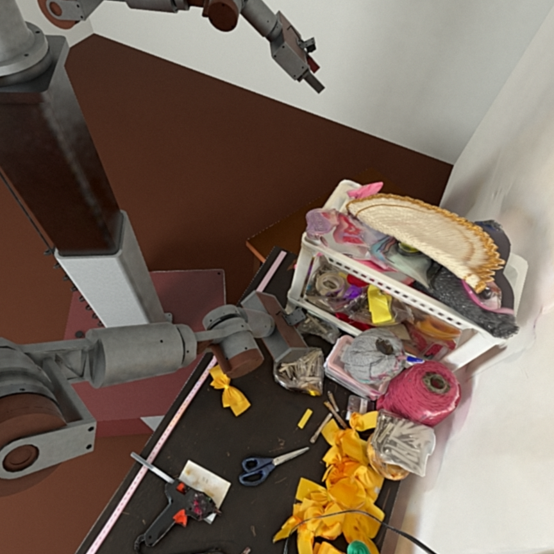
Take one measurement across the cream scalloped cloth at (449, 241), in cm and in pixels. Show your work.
Physical span ≈ 25.7 cm
Edge pixels: (372, 194), (494, 269)
Apparent span = √((494 − 372)² + (269 − 194)²) = 143 px
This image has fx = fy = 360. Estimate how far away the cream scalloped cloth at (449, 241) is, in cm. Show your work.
Depth = focal length × physical span ÷ apparent span = 360 × 25.7 ÷ 143 = 64.7 cm
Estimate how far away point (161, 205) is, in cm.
204.9
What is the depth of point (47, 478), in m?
1.341
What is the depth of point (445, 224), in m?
0.653
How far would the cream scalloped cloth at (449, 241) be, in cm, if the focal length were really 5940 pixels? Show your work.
Depth = focal length × physical span ÷ apparent span = 5940 × 25.7 ÷ 143 = 1067.5 cm
